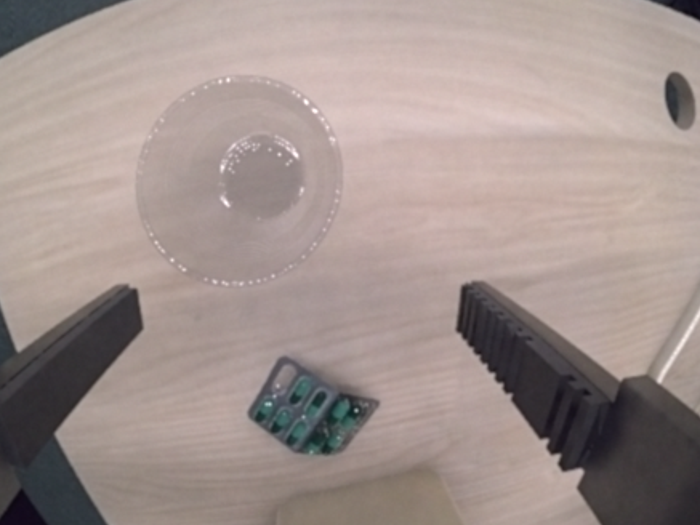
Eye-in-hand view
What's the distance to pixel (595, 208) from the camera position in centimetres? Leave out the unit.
24.6
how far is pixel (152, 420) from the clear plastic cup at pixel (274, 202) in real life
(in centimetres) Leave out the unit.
17.6
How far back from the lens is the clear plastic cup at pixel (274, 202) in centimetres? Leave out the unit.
21.7
